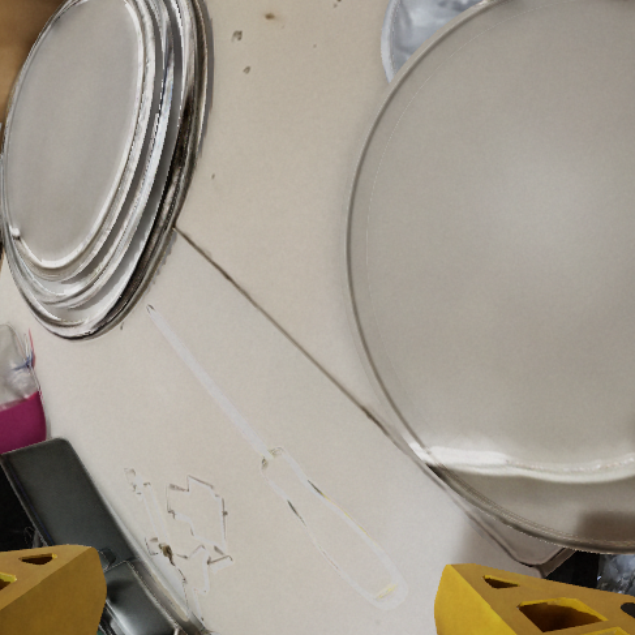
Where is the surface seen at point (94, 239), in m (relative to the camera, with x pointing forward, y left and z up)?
(0.348, 0.173, 0.065)

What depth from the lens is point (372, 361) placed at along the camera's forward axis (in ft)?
0.765

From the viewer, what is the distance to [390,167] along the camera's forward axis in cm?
22.6

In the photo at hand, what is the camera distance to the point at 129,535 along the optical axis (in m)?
0.385

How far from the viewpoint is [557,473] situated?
7.31 inches

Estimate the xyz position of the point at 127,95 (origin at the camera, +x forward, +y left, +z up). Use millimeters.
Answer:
(317, 139, 169)

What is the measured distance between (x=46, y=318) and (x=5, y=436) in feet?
0.429

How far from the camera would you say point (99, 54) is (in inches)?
13.29

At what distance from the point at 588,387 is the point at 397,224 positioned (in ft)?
0.375

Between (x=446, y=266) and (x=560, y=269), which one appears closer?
(x=560, y=269)

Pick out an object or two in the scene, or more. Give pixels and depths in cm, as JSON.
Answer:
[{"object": "oval disc", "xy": [526, 206], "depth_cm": 19.1}]

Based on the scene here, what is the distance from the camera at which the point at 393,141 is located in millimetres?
225

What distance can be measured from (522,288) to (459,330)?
0.113 feet

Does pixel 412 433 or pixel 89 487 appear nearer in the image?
pixel 412 433

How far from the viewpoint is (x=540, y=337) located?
0.624 feet

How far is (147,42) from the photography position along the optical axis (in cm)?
29.2

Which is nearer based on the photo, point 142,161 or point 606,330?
point 606,330

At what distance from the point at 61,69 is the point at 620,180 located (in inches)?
17.95
